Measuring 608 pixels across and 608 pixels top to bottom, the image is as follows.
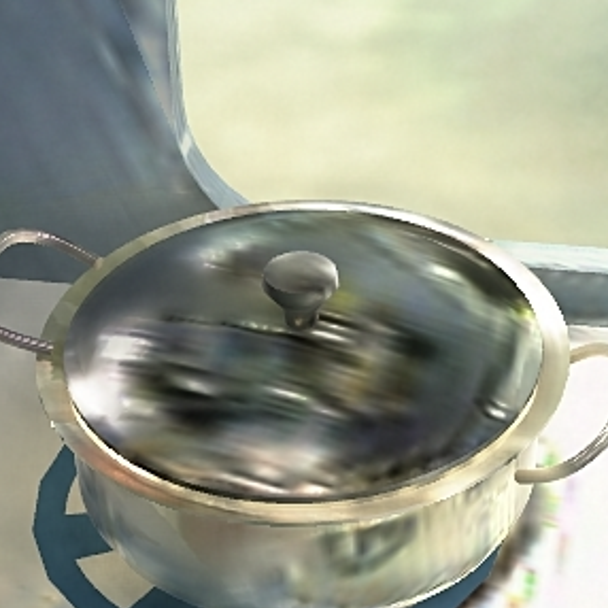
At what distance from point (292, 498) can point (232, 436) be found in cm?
1.7

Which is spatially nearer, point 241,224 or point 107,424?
point 107,424

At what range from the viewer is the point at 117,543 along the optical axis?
0.463 m

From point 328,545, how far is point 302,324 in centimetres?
4.6

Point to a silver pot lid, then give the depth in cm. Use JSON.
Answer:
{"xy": [330, 317], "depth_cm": 46.7}

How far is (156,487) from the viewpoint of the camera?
1.442 ft

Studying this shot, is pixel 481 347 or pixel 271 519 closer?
pixel 271 519

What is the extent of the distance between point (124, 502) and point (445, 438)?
6.0 centimetres

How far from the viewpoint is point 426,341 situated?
462mm

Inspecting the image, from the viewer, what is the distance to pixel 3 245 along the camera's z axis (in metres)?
0.493

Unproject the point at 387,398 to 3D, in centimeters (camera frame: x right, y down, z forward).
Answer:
(1.5, 1.7, 44.9)

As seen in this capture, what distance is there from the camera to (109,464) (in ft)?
1.460

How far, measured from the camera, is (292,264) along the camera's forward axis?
1.511ft

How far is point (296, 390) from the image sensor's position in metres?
0.451

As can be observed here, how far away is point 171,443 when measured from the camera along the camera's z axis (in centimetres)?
44.4

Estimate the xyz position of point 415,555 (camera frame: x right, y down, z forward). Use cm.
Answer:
(2.0, 4.6, 44.8)

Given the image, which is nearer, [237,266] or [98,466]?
[98,466]

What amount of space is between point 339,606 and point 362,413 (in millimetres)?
36
